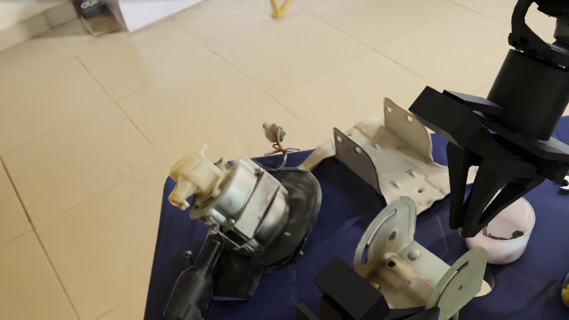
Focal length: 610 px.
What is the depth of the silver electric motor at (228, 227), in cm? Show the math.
True span ~ 14.3 cm
Opposite edges: (186, 152), (259, 280)
Span in the image = sqrt((259 - 186)**2 + (280 - 152)**2) = 147 px
Depth = focal length * true span / span in the image = 610 * 14.3 / 147 = 59.3 cm
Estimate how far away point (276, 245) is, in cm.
57.2
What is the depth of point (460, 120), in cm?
41.4
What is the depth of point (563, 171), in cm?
47.9
